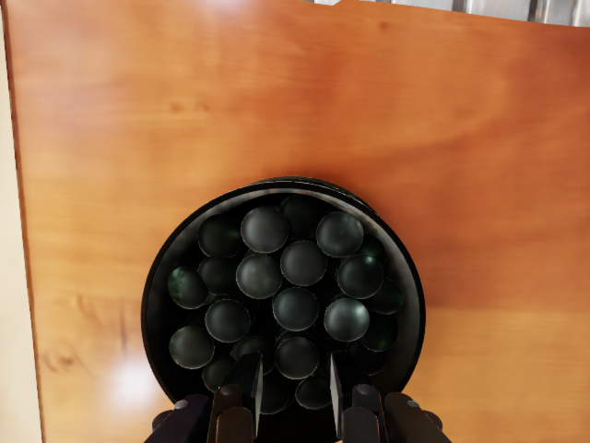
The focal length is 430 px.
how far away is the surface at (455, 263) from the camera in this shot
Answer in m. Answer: I'd say 0.249 m.
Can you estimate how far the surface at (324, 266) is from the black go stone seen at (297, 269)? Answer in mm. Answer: Close to 13 mm.
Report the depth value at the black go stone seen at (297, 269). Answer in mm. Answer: The depth is 192 mm.
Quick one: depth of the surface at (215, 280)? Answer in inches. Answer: Approximately 7.8 in.
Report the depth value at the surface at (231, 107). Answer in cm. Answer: Estimated at 23.1 cm.
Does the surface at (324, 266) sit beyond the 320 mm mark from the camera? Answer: nope
